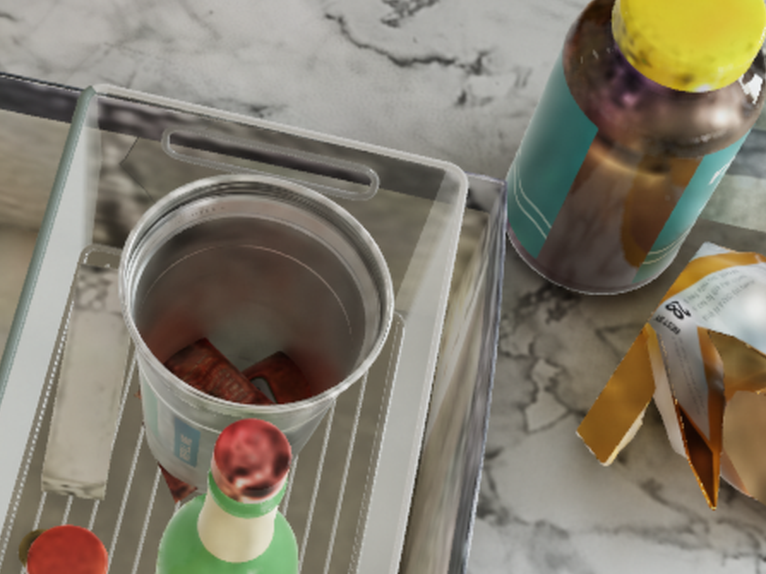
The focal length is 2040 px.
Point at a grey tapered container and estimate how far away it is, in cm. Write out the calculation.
Position in the image: (196, 254)
Edge pixels: (135, 349), (393, 298)
Span in the image = √((393 − 135)² + (349 − 298)²) = 263 px
Real span ≈ 9.5 cm
Depth = focal length × real span / span in the image = 2040 × 9.5 / 263 = 73.7 cm
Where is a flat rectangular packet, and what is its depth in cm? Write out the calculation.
Position in the image: (98, 413)
Edge pixels: (71, 494), (109, 267)
Span in the image = √((109 − 71)² + (494 − 267)²) = 230 px
Real span ≈ 9.8 cm
Depth = focal length × real span / span in the image = 2040 × 9.8 / 230 = 86.9 cm
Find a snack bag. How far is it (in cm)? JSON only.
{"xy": [734, 326], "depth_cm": 80.2}
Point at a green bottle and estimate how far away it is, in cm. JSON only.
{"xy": [216, 556], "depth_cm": 68.3}
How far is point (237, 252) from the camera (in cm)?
78.5
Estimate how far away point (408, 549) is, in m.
0.816
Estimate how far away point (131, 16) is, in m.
0.932
